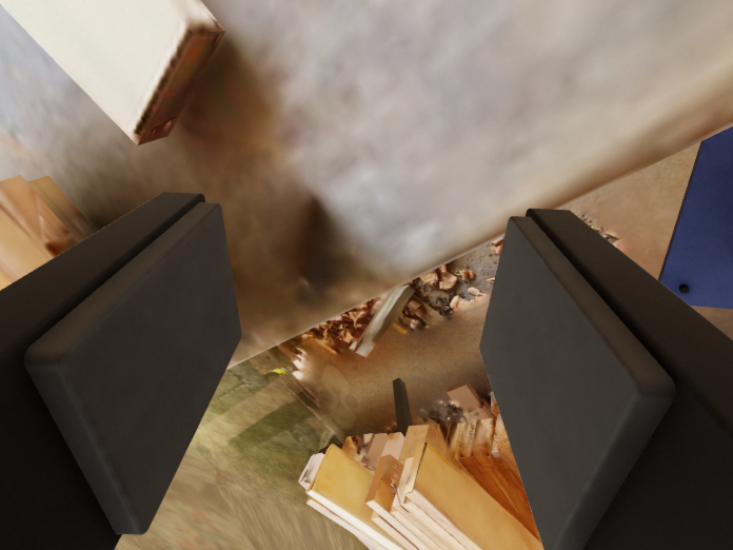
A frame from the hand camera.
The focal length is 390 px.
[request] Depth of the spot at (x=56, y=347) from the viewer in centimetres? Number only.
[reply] 3.1
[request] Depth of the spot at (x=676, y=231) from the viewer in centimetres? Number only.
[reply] 76.4
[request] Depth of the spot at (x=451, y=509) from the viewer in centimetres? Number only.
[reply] 52.3
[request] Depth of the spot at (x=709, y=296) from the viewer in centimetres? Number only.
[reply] 80.3
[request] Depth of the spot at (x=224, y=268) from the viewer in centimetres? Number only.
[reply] 6.5
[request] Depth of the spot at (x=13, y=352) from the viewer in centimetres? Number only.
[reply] 3.0
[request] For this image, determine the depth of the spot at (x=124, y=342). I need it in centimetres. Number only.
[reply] 3.9
